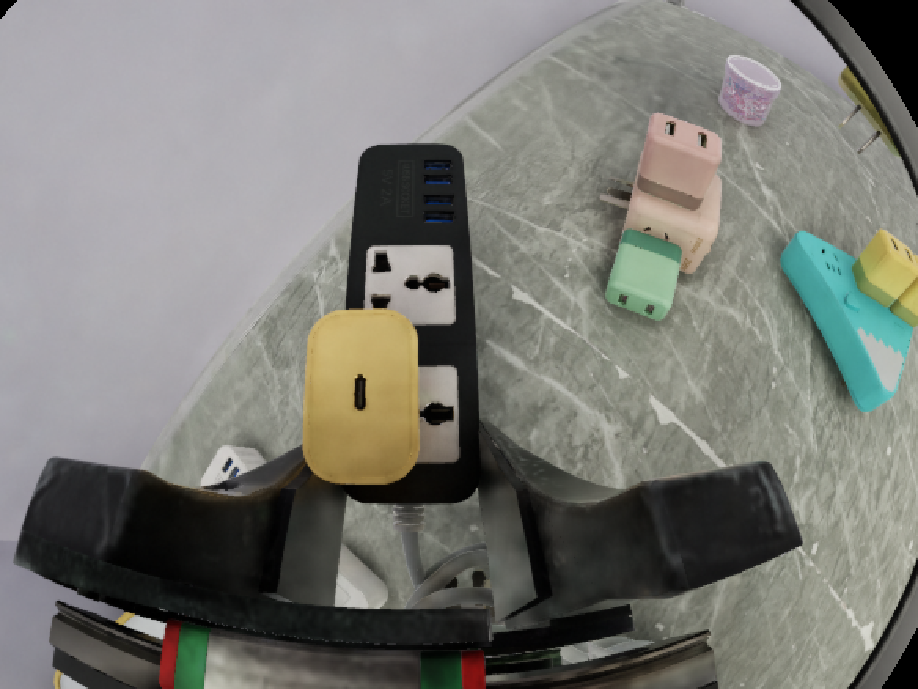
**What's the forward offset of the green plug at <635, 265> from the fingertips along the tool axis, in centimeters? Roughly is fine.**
9 cm from the fingertips.

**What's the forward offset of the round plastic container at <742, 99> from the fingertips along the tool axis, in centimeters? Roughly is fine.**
24 cm from the fingertips.

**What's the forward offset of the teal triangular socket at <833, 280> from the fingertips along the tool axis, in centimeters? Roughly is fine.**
6 cm from the fingertips.

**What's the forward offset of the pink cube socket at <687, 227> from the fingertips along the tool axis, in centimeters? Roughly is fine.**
9 cm from the fingertips.

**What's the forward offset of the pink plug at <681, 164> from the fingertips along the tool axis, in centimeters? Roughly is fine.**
9 cm from the fingertips.

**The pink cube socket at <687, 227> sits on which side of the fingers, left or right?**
I'd say right.

